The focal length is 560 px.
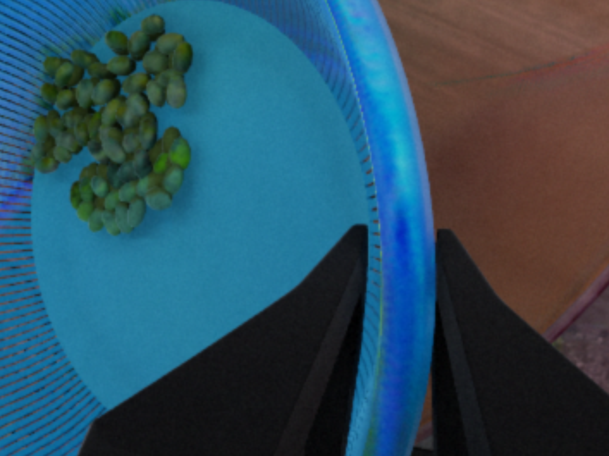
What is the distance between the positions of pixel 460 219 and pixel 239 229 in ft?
0.289

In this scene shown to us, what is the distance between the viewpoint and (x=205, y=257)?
0.236 meters

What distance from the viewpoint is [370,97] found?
97mm

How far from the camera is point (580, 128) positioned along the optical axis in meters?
0.189

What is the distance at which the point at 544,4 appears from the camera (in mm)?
192

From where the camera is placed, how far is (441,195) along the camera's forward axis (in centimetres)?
21.8

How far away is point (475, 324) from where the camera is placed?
0.239 ft

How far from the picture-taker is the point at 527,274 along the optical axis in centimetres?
20.3

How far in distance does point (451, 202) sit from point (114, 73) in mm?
164

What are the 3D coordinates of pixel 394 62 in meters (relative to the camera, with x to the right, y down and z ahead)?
(0.017, -0.031, 0.101)

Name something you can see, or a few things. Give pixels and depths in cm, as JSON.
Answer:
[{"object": "green shelled beans", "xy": [124, 172], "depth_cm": 24.3}, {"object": "blue basket", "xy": [123, 319], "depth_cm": 26.6}]

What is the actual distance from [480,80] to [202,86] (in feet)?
0.386

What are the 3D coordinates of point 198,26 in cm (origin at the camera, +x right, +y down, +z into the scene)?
(-4.8, -8.6, 23.1)

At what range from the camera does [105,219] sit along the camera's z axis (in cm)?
25.1

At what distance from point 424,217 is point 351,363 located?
0.031m
